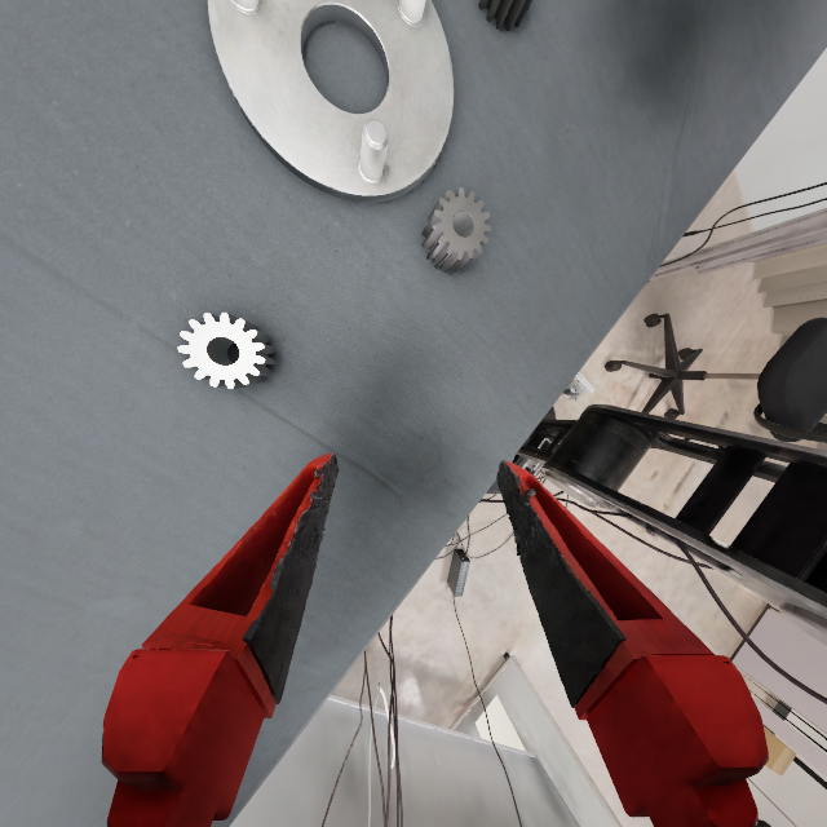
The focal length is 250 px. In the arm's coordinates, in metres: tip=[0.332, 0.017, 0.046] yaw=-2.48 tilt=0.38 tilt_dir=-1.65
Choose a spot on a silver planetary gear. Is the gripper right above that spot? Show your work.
Silver planetary gear: pixel (452, 238)
Going straight down, the gripper lands at: (383, 422)
Error right in the picture ~ 0.039 m
Error up in the picture ~ 0.128 m
Picture right, in the arm's axes = (cos(yaw), sin(yaw)) = (cos(-2.48), sin(-2.48)) = (-0.789, -0.614)
Picture up, in the arm's axes = (-sin(yaw), cos(yaw)) = (0.614, -0.789)
Move = error right * picture right + error up * picture up = 0.039 * (-0.789, -0.614) + 0.128 * (0.614, -0.789) = (0.048, -0.125) m
Goal = tip + move = (0.332, 0.017) + (0.048, -0.125) = (0.380, -0.108) m
Length of the move = sqrt(0.048**2 + (-0.125)**2) = 0.134 m
Lined up (within 0.02 m)? 0.134 >= 0.02, so no
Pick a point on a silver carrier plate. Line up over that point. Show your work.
Silver carrier plate: pixel (275, 39)
Going straight down, the gripper lands at: (383, 422)
Error right in the picture ~ -0.065 m
Error up in the picture ~ 0.217 m
Picture right, in the arm's axes = (cos(yaw), sin(yaw)) = (cos(-2.48), sin(-2.48)) = (-0.789, -0.614)
Picture up, in the arm's axes = (-sin(yaw), cos(yaw)) = (0.614, -0.789)
Move = error right * picture right + error up * picture up = -0.065 * (-0.789, -0.614) + 0.217 * (0.614, -0.789) = (0.185, -0.131) m
Goal = tip + move = (0.332, 0.017) + (0.185, -0.131) = (0.517, -0.114) m
Length of the move = sqrt(0.185**2 + (-0.131)**2) = 0.227 m
Lined up before the move (within 0.02 m)? 0.227 >= 0.02, so no
